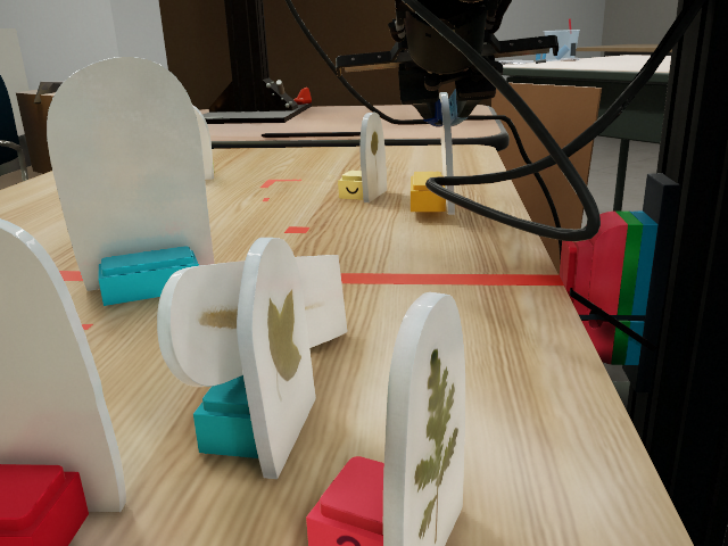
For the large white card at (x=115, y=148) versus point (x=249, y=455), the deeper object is the large white card at (x=115, y=148).
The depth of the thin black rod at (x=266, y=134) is 39 inches.
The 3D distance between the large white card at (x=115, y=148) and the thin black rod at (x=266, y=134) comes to 24 inches.
